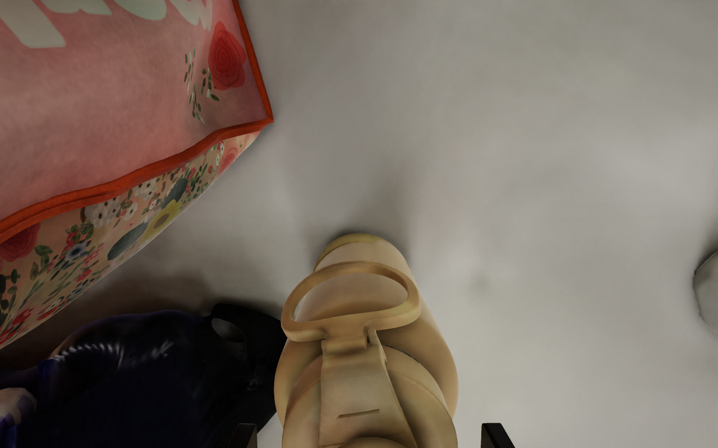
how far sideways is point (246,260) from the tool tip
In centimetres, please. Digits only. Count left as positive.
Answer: 11.1
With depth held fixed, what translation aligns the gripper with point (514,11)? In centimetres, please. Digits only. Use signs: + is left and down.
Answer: [-13.1, -24.6]
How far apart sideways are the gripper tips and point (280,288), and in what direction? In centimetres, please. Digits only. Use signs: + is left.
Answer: 7.9
